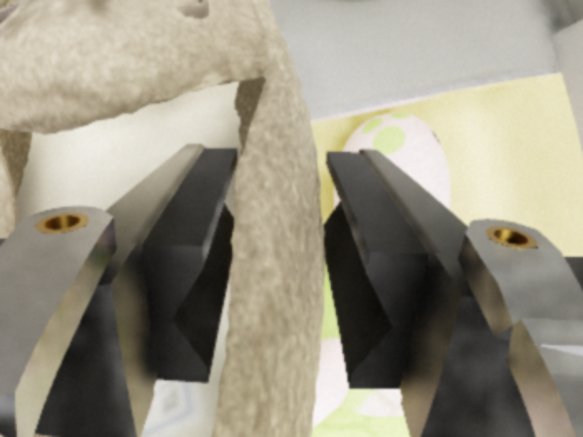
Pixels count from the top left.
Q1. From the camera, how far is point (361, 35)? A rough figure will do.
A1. Around 0.22 m.

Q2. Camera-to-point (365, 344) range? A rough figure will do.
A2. Around 0.06 m.

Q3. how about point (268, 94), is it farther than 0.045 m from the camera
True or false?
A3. True.

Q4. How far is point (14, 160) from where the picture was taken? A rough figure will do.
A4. Around 0.12 m.

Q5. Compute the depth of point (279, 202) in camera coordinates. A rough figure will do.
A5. Around 0.09 m.

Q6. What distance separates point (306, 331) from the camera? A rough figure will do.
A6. Around 0.09 m.

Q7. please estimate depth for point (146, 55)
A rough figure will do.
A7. Around 0.08 m.

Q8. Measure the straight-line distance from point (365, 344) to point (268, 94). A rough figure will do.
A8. Around 0.06 m.

